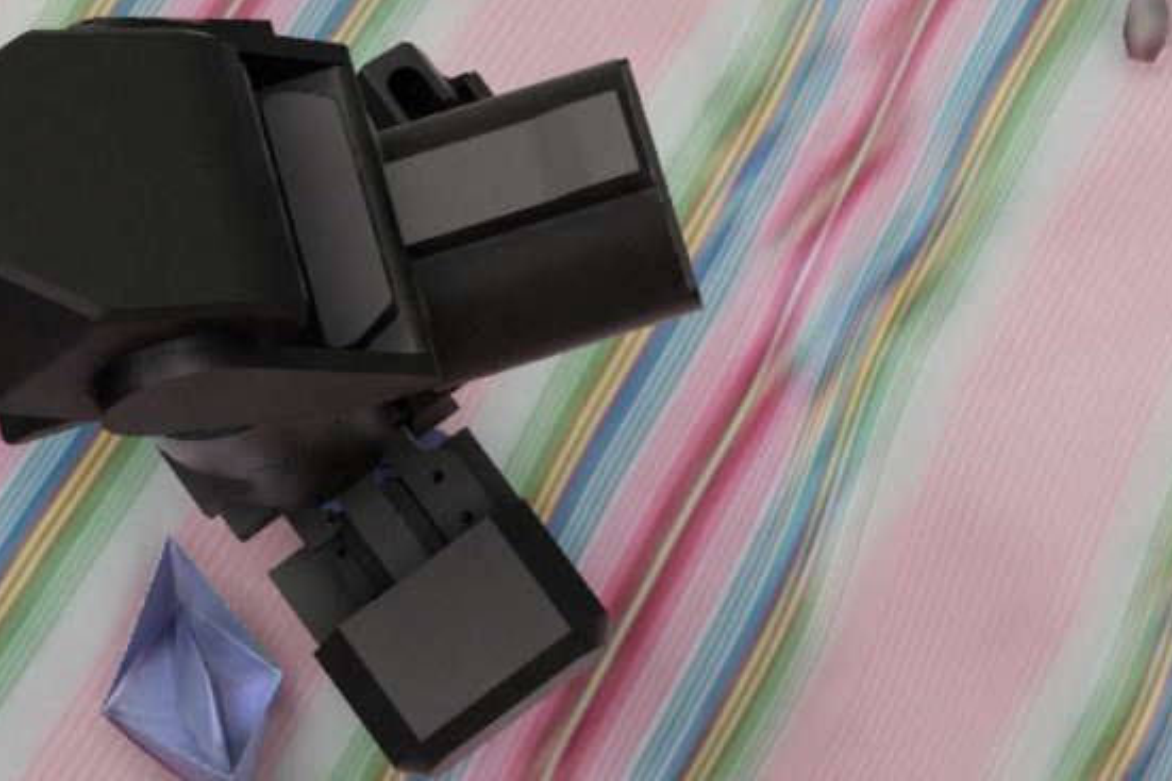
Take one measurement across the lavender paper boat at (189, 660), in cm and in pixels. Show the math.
True span ≈ 4.2 cm
Edge pixels: (128, 638), (278, 694)
Apparent span = √((278 − 128)² + (694 − 638)²) = 160 px
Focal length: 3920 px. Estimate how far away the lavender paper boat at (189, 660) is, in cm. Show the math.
Distance from the camera = focal length × true span ÷ apparent span = 3920 × 4.2 ÷ 160 = 102.9 cm
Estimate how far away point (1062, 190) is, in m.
1.112
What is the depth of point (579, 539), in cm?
105.6
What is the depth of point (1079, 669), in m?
1.057
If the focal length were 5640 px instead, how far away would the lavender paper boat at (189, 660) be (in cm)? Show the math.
Distance from the camera = focal length × true span ÷ apparent span = 5640 × 4.2 ÷ 160 = 148.1 cm
